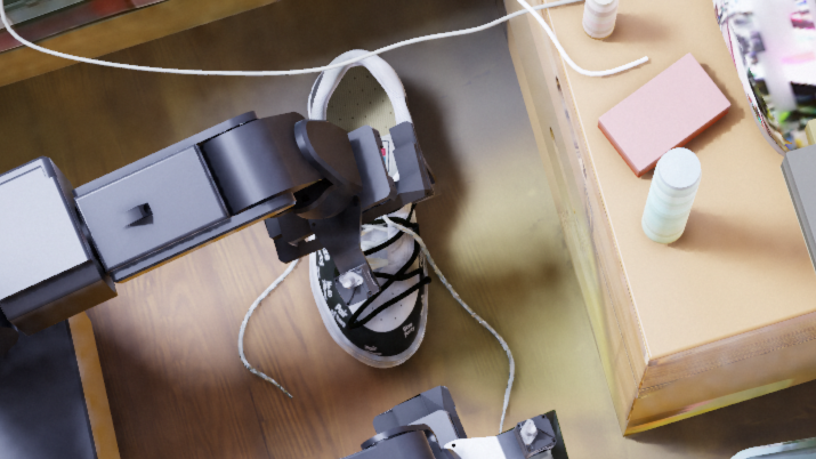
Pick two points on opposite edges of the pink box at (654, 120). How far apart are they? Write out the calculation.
True size ≈ 8.7 cm
Opposite edges: (616, 149), (711, 80)
Apparent size = sqrt((711 - 616)^2 + (149 - 80)^2) = 117 px
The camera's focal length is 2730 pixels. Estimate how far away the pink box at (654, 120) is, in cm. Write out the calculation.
Distance = focal length * true size / apparent size = 2730 * 8.7 / 117 = 203.0 cm
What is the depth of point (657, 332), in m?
1.986
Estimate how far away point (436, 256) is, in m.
2.467
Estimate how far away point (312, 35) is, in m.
2.501
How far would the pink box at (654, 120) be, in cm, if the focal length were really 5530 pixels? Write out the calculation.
Distance = focal length * true size / apparent size = 5530 * 8.7 / 117 = 411.2 cm
